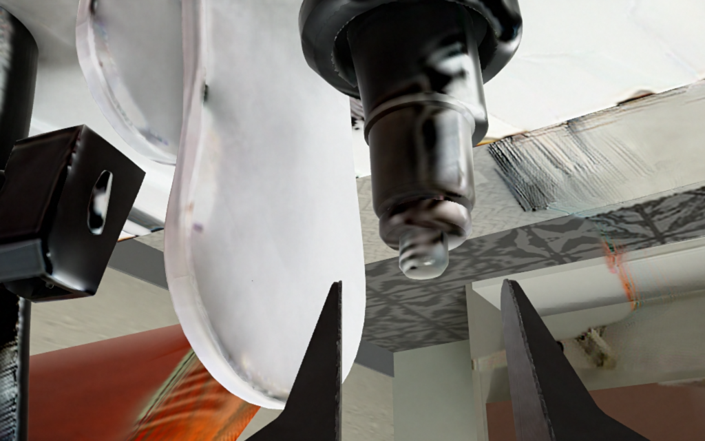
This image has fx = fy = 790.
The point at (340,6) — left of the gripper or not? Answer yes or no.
Yes.

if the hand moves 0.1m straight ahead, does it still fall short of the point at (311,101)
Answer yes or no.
No.

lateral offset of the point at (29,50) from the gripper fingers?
Left: 0.096m.

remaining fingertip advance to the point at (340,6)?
0.040m.

